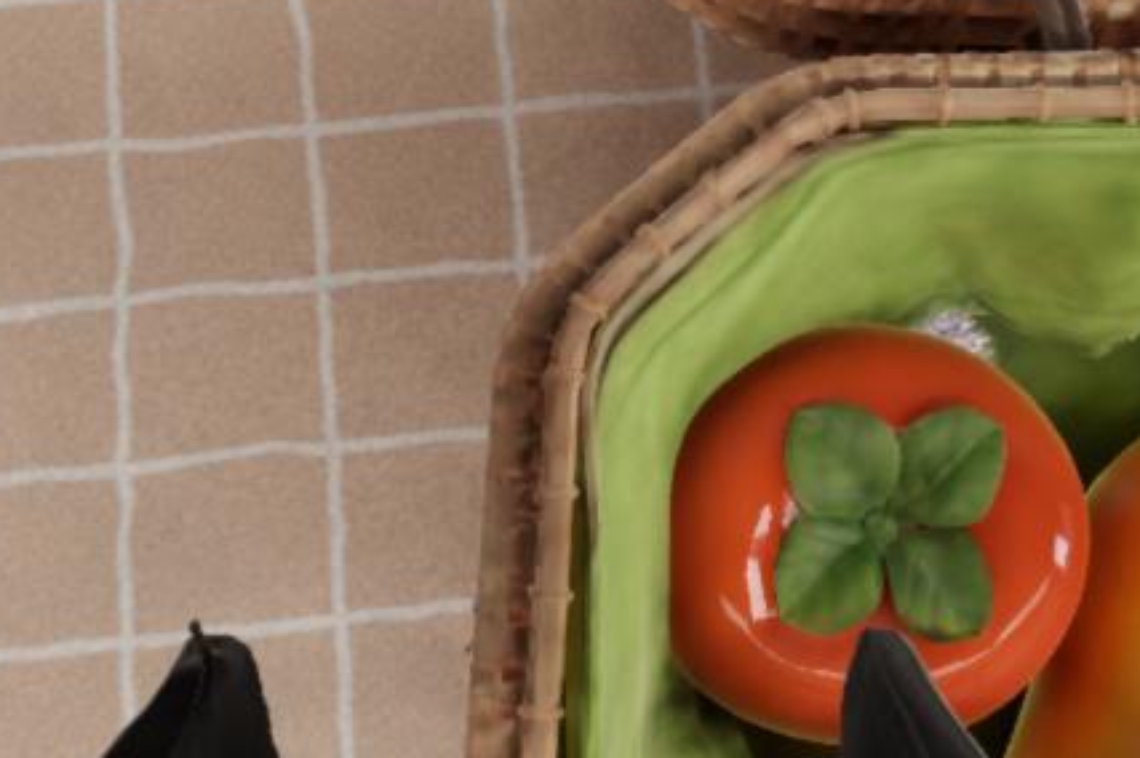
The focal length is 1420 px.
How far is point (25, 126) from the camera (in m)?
0.341
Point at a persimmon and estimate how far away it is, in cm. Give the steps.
Location: (858, 449)
Edge pixels: (670, 533), (1088, 533)
Span in the image = 1088 − 670 = 418 px
Real span ≈ 7.7 cm
Distance from the camera = focal length × real span / span in the image = 1420 × 7.7 / 418 = 26.2 cm
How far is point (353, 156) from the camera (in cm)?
34.0
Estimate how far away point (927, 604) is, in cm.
25.8
